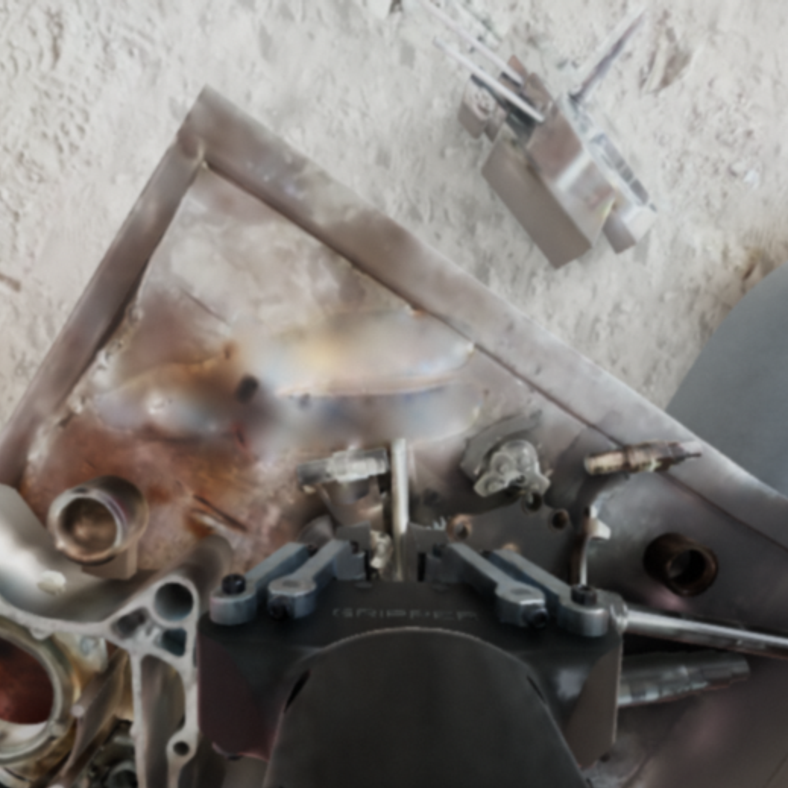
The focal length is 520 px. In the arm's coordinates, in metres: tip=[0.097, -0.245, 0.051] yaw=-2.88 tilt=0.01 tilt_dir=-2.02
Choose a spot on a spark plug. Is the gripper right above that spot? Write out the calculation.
Spark plug: pixel (647, 457)
Where the gripper would land: (383, 499)
Error right in the image ≈ 0.134 m
Error up in the image ≈ 0.028 m
Image right, in the arm's axes = (cos(yaw), sin(yaw)) = (cos(-2.88), sin(-2.88)) = (-0.966, -0.259)
Image up, in the arm's axes = (-sin(yaw), cos(yaw)) = (0.259, -0.966)
Move = error right · image right + error up · image up = 0.134 · (-0.966, -0.259) + 0.028 · (0.259, -0.966) = (-0.122, -0.062) m
Target = tip + move = (0.097, -0.245) + (-0.122, -0.062) = (-0.025, -0.307) m
Length of the move = √((-0.122)² + (-0.062)²) = 0.137 m
Lined up (within 0.02 m)? 0.137 ≥ 0.02, so no
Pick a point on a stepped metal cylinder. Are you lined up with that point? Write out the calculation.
Stepped metal cylinder: pixel (656, 676)
Where the gripper would land: (383, 499)
Error right in the image ≈ 0.147 m
Error up in the image ≈ -0.089 m
Image right, in the arm's axes = (cos(yaw), sin(yaw)) = (cos(-2.88), sin(-2.88)) = (-0.966, -0.259)
Image up, in the arm's axes = (-sin(yaw), cos(yaw)) = (0.259, -0.966)
Move = error right · image right + error up · image up = 0.147 · (-0.966, -0.259) + (-0.089) · (0.259, -0.966) = (-0.165, 0.048) m
Target = tip + move = (0.097, -0.245) + (-0.165, 0.048) = (-0.068, -0.197) m
Length of the move = √((-0.165)² + 0.048²) = 0.172 m
Lined up (within 0.02 m)? 0.172 ≥ 0.02, so no
